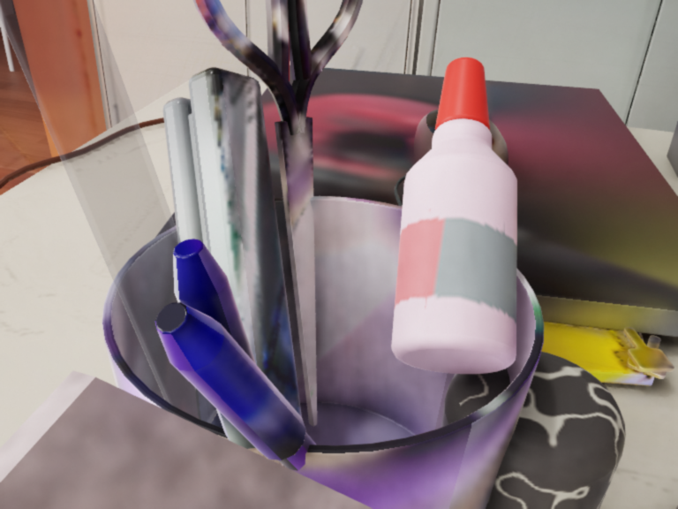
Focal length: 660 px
1. Out of the scissors seen at (298, 135) and the glue bottle seen at (450, 212), which is closer in?
The glue bottle
2. I'd like the distance from the camera to pixel (392, 98). No need to be exact.
About 57 cm
3. For this image, determine the depth of the pen seen at (199, 336). No need to be exact.
About 9 cm
4. Distance from camera to pixel (585, 275): does it exceed 20 cm? (yes/no)
Yes
